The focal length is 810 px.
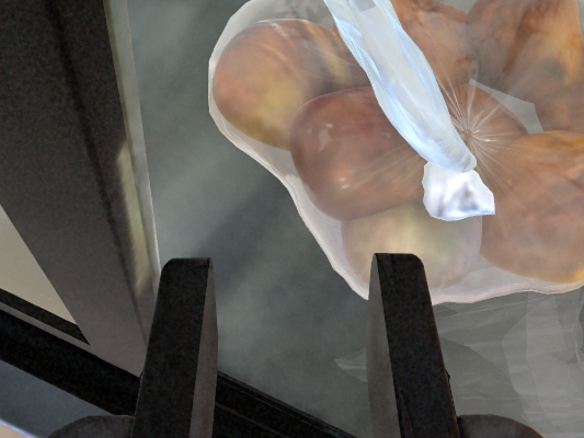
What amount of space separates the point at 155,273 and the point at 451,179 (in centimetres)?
10.8

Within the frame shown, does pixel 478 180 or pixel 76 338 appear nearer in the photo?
pixel 478 180

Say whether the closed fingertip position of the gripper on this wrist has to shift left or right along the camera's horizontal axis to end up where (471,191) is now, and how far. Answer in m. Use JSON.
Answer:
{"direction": "right", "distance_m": 0.061}

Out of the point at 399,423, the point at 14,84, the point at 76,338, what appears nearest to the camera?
the point at 399,423

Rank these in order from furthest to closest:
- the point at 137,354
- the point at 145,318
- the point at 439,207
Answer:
1. the point at 137,354
2. the point at 439,207
3. the point at 145,318

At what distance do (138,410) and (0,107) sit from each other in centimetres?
5.8

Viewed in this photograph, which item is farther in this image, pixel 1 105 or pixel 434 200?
pixel 434 200

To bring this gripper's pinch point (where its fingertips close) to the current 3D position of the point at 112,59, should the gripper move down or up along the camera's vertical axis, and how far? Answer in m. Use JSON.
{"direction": "up", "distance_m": 0.035}

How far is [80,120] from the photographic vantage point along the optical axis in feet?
0.375

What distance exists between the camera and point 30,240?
203 mm

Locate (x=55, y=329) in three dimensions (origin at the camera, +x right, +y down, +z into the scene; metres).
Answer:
(-0.104, 0.048, 0.353)

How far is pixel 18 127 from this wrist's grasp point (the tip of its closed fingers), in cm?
5.2

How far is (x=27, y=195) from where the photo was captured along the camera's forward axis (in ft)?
0.538

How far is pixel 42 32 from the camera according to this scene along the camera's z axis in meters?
0.094

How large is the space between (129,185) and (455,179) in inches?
5.71

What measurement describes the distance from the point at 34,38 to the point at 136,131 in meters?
0.043

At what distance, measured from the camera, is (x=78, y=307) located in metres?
0.266

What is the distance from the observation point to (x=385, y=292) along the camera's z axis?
104 mm

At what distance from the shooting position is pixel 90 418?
9.1 cm

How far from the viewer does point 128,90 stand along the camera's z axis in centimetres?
12.4

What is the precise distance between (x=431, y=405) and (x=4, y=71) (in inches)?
2.79

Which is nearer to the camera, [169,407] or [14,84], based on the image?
[169,407]

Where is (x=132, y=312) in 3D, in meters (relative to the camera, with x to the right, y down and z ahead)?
(-0.046, 0.027, 0.232)

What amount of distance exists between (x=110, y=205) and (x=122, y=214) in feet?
0.037

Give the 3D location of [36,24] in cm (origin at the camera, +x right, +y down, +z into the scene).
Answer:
(-2.9, -2.2, 9.2)

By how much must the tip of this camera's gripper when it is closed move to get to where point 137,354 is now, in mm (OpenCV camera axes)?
(-59, 39, 187)

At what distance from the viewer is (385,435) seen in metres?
0.100
